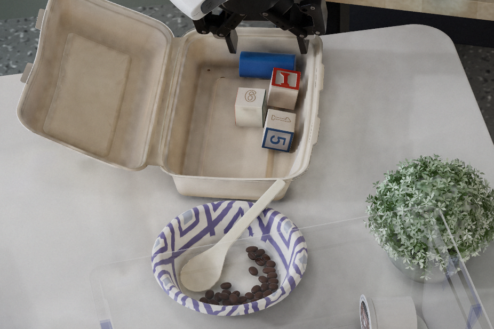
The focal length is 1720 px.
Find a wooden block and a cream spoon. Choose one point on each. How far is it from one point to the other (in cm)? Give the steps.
Wooden block: at (285, 125), depth ≈ 178.9 cm
Cream spoon: at (253, 215), depth ≈ 168.8 cm
Offset in the image plane ≈ 9.6 cm
Depth offset = 178.9 - 168.8 = 10.1 cm
Straight-line distance = √(offset in the image plane² + depth offset²) = √(9.6² + 10.1²) = 13.9 cm
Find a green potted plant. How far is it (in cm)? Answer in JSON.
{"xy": [454, 198], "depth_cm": 159.4}
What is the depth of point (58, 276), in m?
1.690
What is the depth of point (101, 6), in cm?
188.3
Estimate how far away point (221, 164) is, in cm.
178.8
